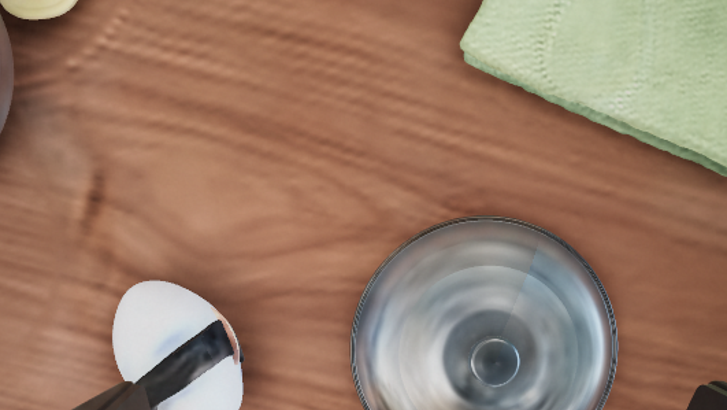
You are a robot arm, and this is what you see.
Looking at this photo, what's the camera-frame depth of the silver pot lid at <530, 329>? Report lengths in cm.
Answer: roughly 28.8 cm
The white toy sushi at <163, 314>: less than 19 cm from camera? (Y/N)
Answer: N
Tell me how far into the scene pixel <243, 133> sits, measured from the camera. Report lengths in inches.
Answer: roughly 11.7 in
